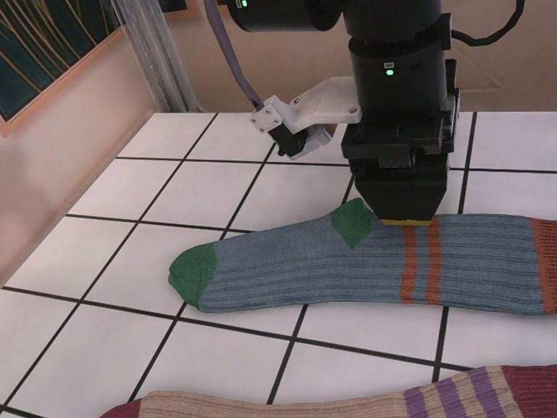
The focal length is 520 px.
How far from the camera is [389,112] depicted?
1.064ft

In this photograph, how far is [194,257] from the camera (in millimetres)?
446

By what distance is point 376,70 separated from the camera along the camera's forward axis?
0.308m

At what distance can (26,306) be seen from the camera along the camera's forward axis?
464mm

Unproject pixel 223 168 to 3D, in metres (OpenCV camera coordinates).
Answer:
(-0.059, -0.043, 0.554)

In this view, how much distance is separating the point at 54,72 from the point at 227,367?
370 mm

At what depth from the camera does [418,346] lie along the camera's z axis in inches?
13.68

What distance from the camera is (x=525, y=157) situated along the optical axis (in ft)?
1.508

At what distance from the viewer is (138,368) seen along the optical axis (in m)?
0.387

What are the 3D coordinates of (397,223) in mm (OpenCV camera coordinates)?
(84, 10, 367)

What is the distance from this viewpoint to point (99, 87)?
610 mm

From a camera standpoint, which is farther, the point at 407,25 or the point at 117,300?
the point at 117,300

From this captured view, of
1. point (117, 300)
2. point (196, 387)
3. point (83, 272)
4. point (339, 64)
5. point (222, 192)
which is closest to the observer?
point (196, 387)

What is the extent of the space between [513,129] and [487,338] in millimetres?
236

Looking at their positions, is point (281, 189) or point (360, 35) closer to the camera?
point (360, 35)

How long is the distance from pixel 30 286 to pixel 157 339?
0.163 m

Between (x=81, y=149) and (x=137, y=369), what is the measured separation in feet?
0.982

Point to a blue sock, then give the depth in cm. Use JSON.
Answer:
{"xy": [387, 299], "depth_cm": 37.5}
